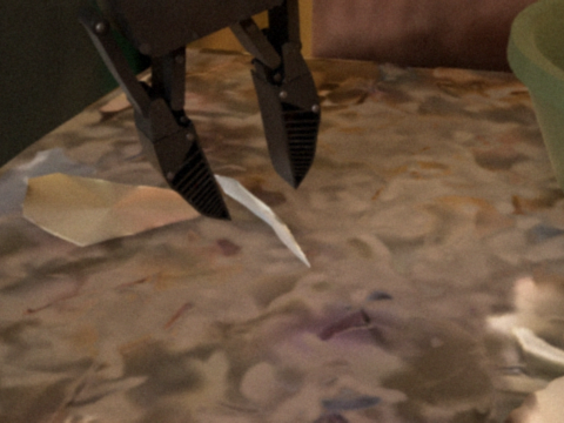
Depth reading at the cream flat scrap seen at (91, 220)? 51.2cm
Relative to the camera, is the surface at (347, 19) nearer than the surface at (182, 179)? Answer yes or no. no
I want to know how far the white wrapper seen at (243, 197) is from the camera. 52.4cm
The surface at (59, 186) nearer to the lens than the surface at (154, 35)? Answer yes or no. no
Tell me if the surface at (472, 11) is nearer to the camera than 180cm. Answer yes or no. yes
